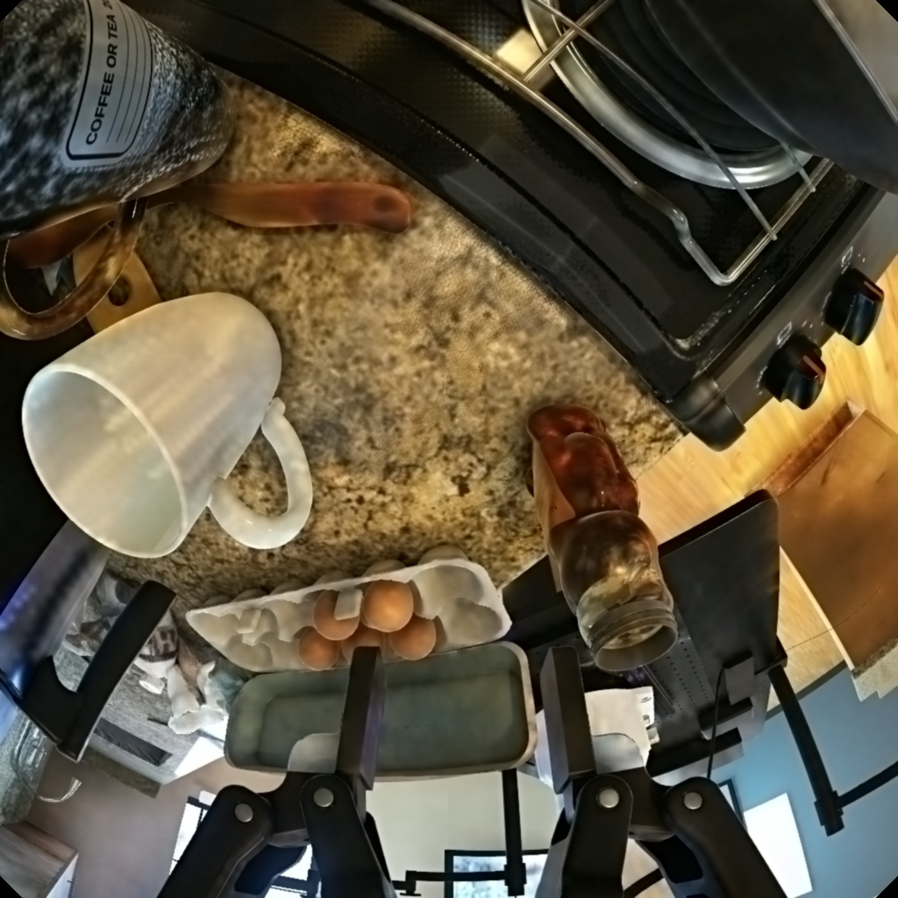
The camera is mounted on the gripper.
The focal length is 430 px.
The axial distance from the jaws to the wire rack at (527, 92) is thirteen centimetres.
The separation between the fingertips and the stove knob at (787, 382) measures twenty-six centimetres.
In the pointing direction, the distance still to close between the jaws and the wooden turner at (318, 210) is fifteen centimetres.
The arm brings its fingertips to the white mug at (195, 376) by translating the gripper ten centimetres left, six centimetres up and seven centimetres forward.
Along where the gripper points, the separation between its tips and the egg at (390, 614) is eleven centimetres.
